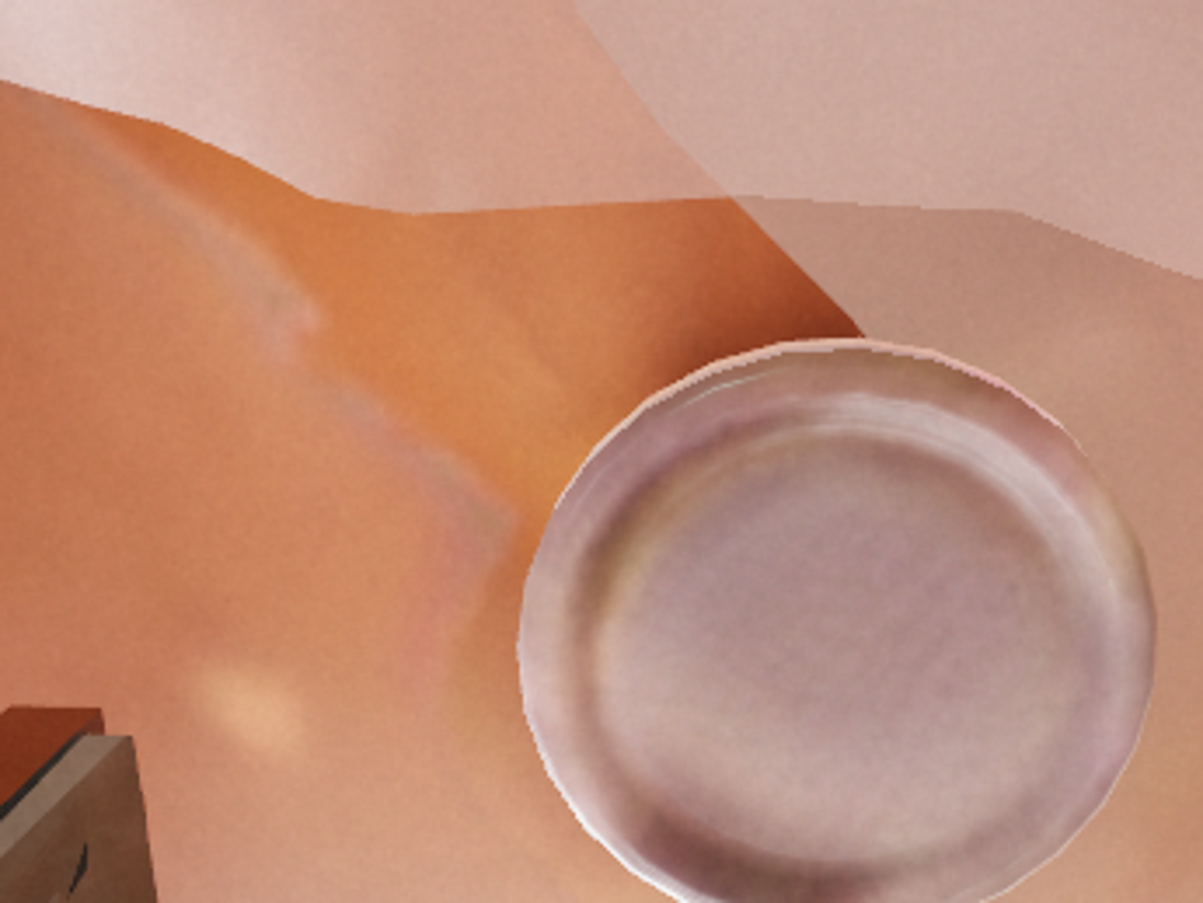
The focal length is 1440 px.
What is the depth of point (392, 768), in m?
0.125
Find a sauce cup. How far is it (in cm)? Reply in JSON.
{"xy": [720, 688], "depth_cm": 9.4}
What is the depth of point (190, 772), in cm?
12.6
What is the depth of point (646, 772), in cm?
9.7
